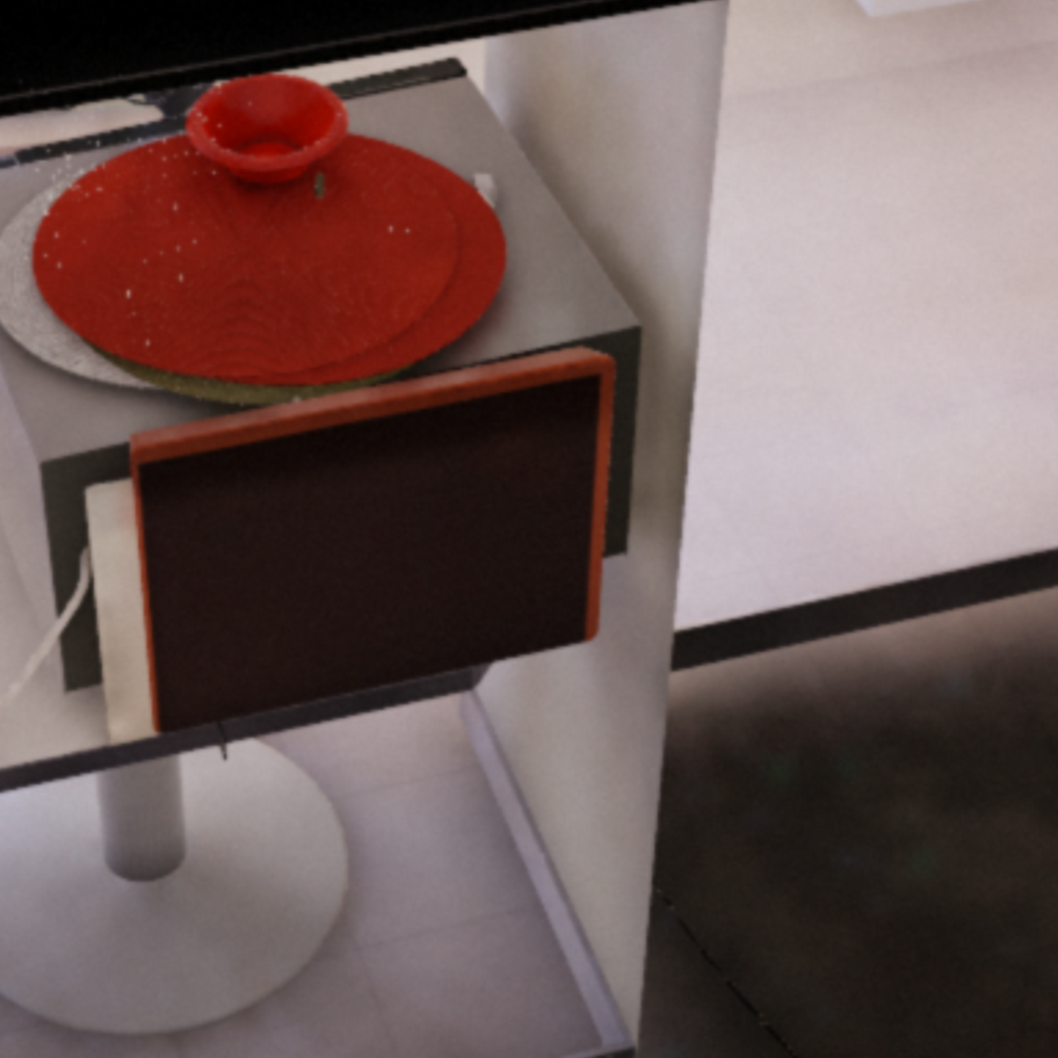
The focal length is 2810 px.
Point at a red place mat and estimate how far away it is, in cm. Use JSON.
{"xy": [468, 283], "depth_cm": 250.8}
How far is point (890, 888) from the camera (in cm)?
331.2
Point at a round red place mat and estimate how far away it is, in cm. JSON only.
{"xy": [313, 288], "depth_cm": 249.9}
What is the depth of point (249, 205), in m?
2.594
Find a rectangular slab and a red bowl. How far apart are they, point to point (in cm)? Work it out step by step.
Rectangular slab: at (470, 462), depth ≈ 242.5 cm
Red bowl: at (308, 100), depth ≈ 265.4 cm
Difference across the image ≈ 36.9 cm
Depth difference = 265.4 − 242.5 = 22.9 cm
Straight-line distance = √(difference across the image² + depth difference²) = √(36.9² + 22.9²) = 43.4 cm
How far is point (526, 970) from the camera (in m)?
3.220
